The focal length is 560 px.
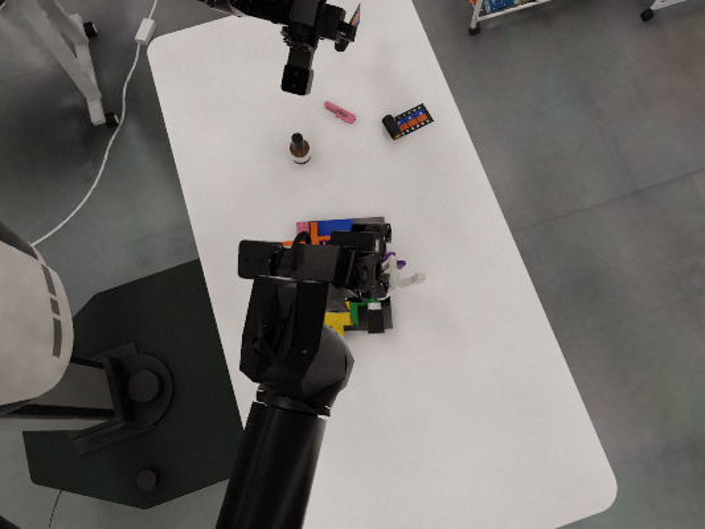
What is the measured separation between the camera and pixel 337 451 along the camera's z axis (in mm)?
1000

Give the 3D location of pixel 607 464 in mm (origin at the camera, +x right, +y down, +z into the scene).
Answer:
(449, 352, 980)

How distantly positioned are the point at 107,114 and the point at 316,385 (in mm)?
1863

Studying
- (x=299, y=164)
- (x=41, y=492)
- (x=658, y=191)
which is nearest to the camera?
(x=299, y=164)

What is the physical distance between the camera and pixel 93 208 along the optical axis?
1.992 metres

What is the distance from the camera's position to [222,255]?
110.8 cm

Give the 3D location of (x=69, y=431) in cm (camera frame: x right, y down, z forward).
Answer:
(-70.3, 41.5, 139.2)

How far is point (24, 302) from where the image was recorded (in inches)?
26.76

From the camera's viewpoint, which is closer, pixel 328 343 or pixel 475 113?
pixel 328 343

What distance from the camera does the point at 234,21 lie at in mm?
1258

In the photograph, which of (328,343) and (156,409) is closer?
(328,343)

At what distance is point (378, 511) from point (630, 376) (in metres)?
1.166

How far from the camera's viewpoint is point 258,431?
19.86 inches

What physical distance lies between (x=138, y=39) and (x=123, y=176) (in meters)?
0.560

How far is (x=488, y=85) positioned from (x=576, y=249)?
2.267ft

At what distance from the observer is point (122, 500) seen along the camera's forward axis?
1425 millimetres

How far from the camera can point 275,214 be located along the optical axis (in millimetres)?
1128

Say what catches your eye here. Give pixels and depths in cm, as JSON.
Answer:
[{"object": "film", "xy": [393, 128], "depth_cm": 114.6}]
